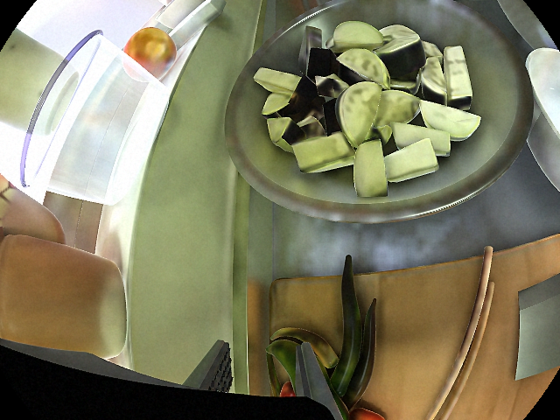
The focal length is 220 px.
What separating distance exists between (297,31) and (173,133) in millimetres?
193

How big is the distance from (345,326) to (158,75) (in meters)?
0.30

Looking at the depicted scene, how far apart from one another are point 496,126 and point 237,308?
24.0cm

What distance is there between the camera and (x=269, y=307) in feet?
0.57

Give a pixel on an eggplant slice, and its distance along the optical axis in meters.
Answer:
(402, 52), 0.131 meters

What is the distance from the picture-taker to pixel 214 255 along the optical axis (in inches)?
6.62

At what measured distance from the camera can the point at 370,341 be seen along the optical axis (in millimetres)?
116

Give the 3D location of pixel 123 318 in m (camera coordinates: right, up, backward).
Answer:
(-0.090, -0.063, -0.095)

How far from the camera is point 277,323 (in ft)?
0.55

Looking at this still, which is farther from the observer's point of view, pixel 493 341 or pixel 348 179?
pixel 348 179

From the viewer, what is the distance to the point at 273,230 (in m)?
0.22

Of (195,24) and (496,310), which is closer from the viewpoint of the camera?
(496,310)

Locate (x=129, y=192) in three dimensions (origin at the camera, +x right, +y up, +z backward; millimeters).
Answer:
(-112, 13, -138)

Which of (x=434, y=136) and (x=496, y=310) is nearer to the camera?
(x=496, y=310)

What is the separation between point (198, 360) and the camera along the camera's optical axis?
12.8 centimetres

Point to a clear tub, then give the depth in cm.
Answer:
(73, 125), 8.1 cm

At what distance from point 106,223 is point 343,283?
210 mm

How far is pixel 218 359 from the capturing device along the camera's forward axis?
0.239 feet

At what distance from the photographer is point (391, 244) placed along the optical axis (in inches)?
6.10
